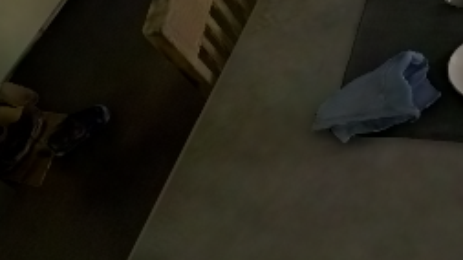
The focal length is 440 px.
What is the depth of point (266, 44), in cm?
82.5
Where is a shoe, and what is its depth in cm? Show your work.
Pixel: (74, 129)
Edges: (49, 147), (105, 106)
Apparent size = √((105 - 49)² + (147 - 106)²) = 69 px
Physical size ≈ 28.6 cm
Distance from the camera = focal length · physical size / apparent size = 440 · 28.6 / 69 = 182.4 cm
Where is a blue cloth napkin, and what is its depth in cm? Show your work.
Pixel: (388, 94)
Edges: (331, 129), (426, 76)
Apparent size = √((426 - 331)² + (129 - 76)²) = 109 px
Physical size ≈ 16.4 cm
Distance from the camera = focal length · physical size / apparent size = 440 · 16.4 / 109 = 66.2 cm
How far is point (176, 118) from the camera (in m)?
1.847
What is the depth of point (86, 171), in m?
1.837
